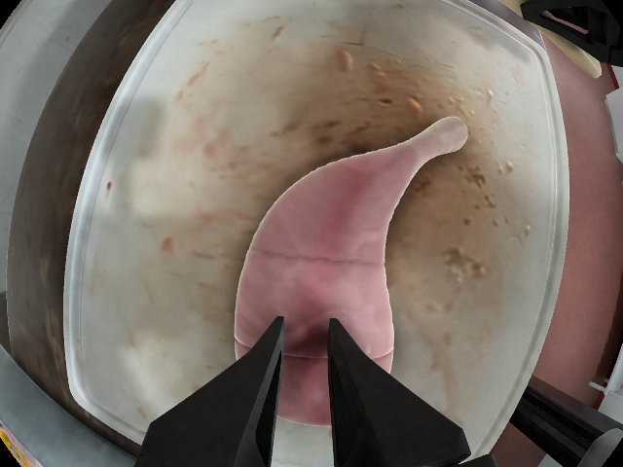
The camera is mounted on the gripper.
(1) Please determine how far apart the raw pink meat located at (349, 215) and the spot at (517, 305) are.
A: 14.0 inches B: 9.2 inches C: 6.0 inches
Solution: C
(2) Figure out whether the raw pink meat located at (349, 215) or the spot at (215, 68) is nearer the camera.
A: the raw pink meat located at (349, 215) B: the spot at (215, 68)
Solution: A
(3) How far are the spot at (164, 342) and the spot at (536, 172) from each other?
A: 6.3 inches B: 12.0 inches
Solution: B
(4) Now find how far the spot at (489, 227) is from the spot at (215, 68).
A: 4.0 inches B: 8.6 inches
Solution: B
